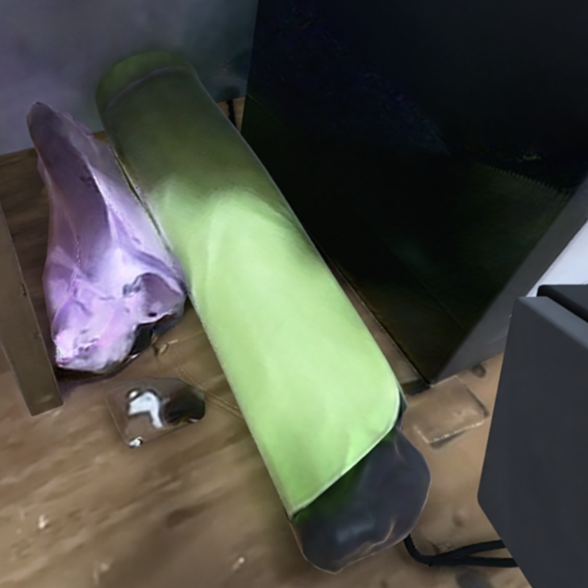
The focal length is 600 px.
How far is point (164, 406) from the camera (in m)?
0.244
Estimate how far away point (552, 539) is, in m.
0.057
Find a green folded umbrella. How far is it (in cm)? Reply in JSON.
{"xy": [212, 203], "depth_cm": 25.9}
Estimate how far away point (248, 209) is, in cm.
25.7
